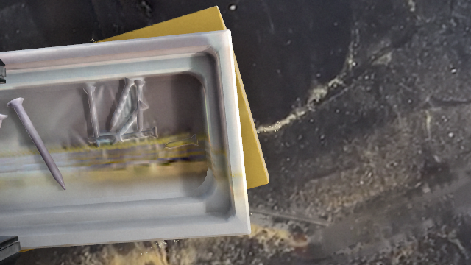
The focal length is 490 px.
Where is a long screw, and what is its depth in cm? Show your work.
Location: (41, 149)
Opposite edges: (13, 99), (62, 175)
Size in the image = √((62 - 13)² + (175 - 99)²) = 90 px
Real size ≈ 3.7 cm
Distance = focal length · real size / size in the image = 490 · 3.7 / 90 = 20.1 cm
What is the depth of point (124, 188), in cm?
20.1
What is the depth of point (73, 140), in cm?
20.2
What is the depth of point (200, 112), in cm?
19.8
